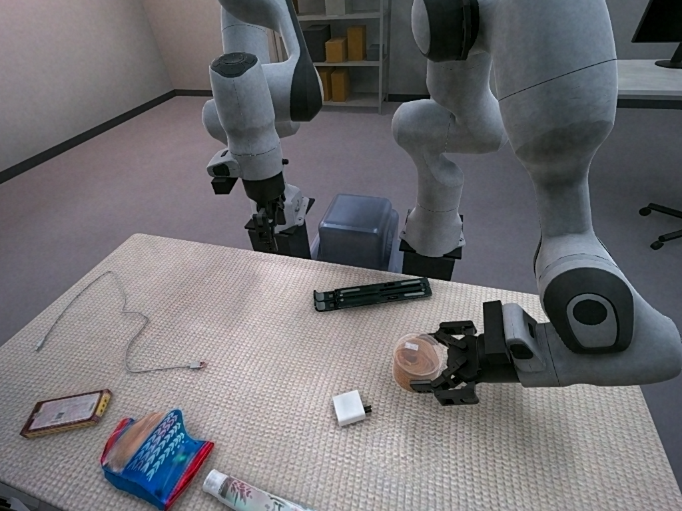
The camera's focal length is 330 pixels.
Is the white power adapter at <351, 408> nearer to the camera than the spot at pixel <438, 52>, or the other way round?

The spot at pixel <438, 52>

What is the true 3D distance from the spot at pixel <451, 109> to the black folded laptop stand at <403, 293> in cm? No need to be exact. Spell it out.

Forty-two centimetres

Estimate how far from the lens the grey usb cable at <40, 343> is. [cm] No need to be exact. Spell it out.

Seventy-six centimetres

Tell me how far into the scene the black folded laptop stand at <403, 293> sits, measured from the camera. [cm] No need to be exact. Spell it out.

Eighty centimetres

